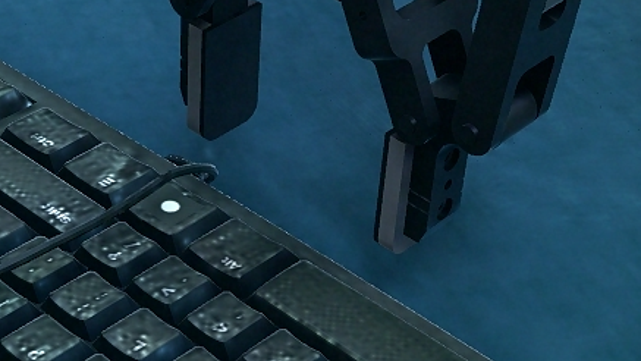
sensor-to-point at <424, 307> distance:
47.0 cm
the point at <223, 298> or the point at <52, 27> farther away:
the point at <52, 27>
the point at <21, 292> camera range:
43.6 cm
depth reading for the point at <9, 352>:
41.3 cm
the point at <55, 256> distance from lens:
44.2 cm
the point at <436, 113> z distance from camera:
42.8 cm
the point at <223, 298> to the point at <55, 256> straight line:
4.5 cm
